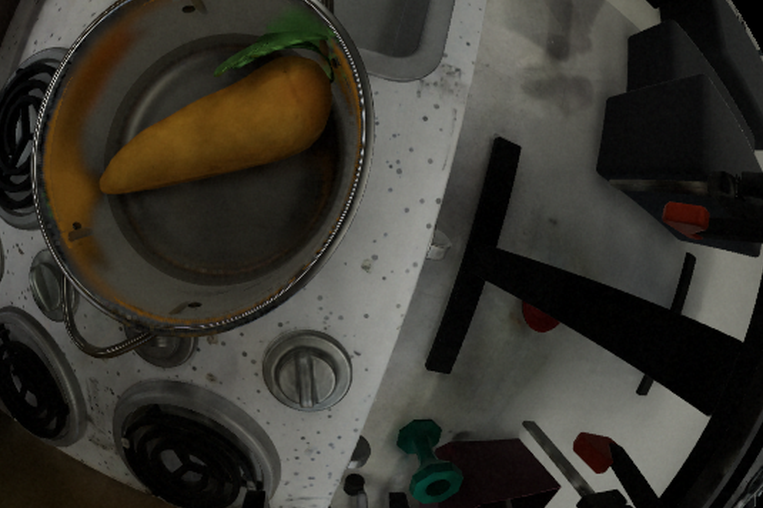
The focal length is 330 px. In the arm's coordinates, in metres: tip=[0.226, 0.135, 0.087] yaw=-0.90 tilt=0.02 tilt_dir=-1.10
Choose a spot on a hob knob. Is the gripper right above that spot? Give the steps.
Hob knob: at (308, 373)
Spot straight below the gripper: (327, 387)
Error right in the picture ≈ -0.009 m
Error up in the picture ≈ 0.014 m
Picture right, in the arm's axes = (cos(yaw), sin(yaw)) = (cos(-0.90), sin(-0.90)) = (0.622, -0.783)
Picture up, in the arm's axes = (-sin(yaw), cos(yaw)) = (0.783, 0.622)
Move = error right × picture right + error up × picture up = -0.009 × (0.622, -0.783) + 0.014 × (0.783, 0.622) = (0.005, 0.016) m
Goal = tip + move = (0.226, 0.135) + (0.005, 0.016) = (0.231, 0.151) m
Distance to move = √(0.005² + 0.016²) = 0.017 m
Lined up (within 0.02 m)? 0.017 < 0.02, so yes
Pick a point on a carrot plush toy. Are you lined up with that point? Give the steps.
Carrot plush toy: at (254, 106)
Spot straight below the gripper: (327, 387)
Error right in the picture ≈ -0.023 m
Error up in the picture ≈ 0.135 m
Picture right, in the arm's axes = (cos(yaw), sin(yaw)) = (cos(-0.90), sin(-0.90)) = (0.622, -0.783)
Picture up, in the arm's axes = (-sin(yaw), cos(yaw)) = (0.783, 0.622)
Move = error right × picture right + error up × picture up = -0.023 × (0.622, -0.783) + 0.135 × (0.783, 0.622) = (0.091, 0.102) m
Goal = tip + move = (0.226, 0.135) + (0.091, 0.102) = (0.317, 0.237) m
Distance to move = √(0.091² + 0.102²) = 0.137 m
Lined up (within 0.02 m)? 0.137 ≥ 0.02, so no
